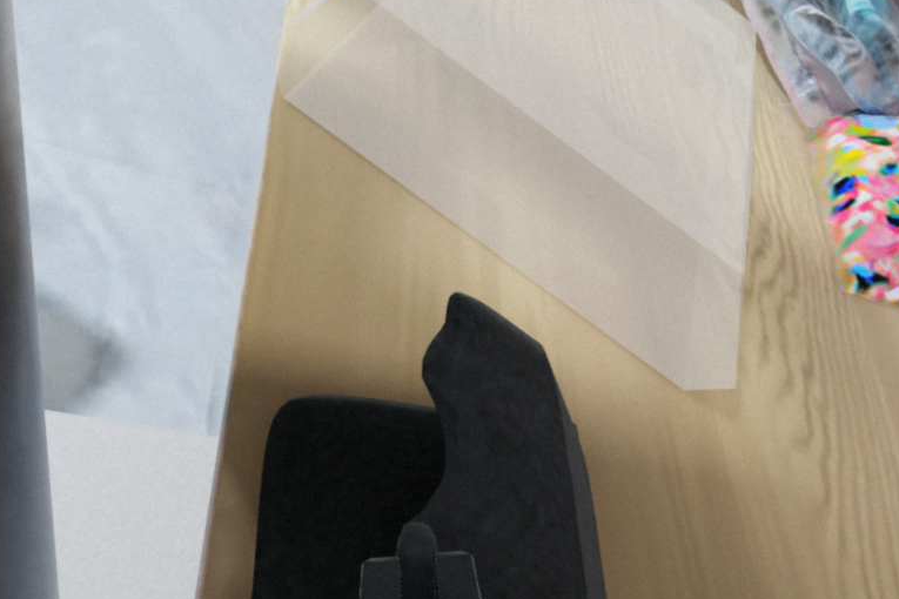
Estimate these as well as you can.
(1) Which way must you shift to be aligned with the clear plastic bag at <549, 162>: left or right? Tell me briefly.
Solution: Going by the photo, right.
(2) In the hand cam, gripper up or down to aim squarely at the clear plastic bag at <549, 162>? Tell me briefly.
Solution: That's a move up.
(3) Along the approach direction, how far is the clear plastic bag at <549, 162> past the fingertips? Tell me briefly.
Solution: Looks like 283 mm.
